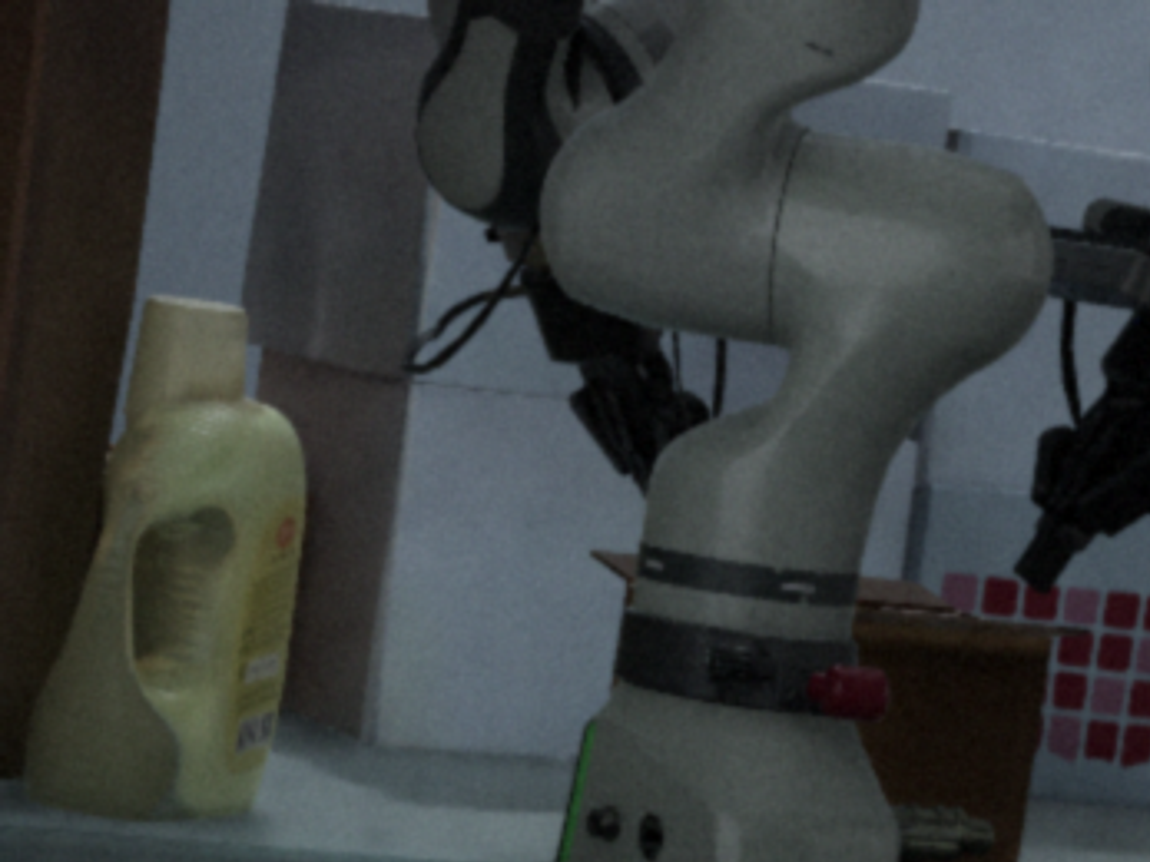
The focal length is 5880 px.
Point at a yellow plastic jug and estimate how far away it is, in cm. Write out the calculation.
Pixel: (157, 691)
Edges: (130, 821), (224, 401)
Apparent size = √((224 - 130)² + (821 - 401)²) = 430 px
True size ≈ 22.5 cm
Distance = focal length · true size / apparent size = 5880 · 22.5 / 430 = 307.7 cm
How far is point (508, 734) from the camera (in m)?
3.544
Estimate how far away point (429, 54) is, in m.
3.521
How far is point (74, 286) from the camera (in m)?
3.042
